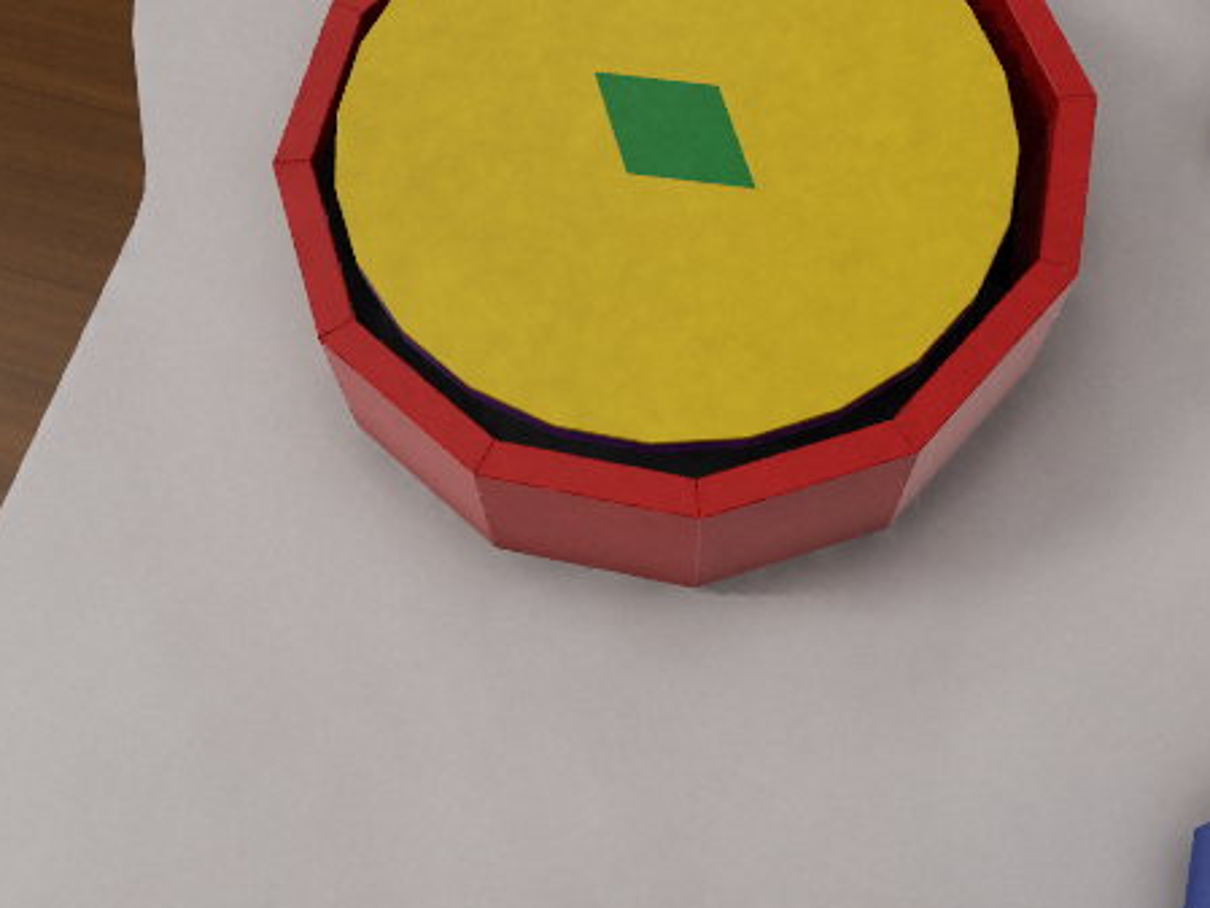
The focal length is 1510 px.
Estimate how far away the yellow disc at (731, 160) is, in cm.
27.8
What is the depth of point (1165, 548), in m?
0.285
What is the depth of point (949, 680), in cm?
27.6
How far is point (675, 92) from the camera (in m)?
0.284
